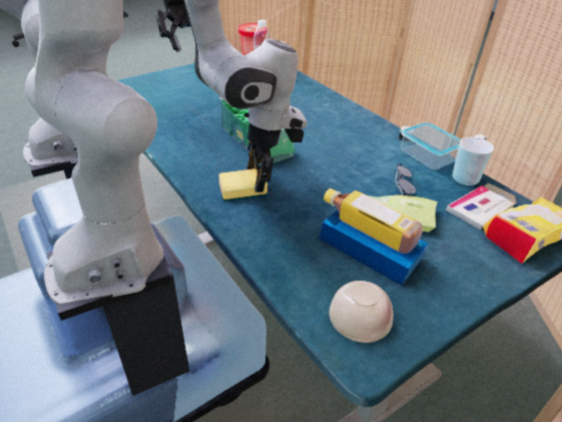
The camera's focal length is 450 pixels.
From where the picture was taken, the spot at (167, 174) is about 117 cm away.
The additional distance from the camera to the light blue mug @ (474, 163), beyond the white bowl @ (355, 322), is 34 cm.
The blue box @ (370, 250) has a depth from the camera of 90 cm.
The distance between the lens and the yellow sponge @ (240, 188) is 107 cm.
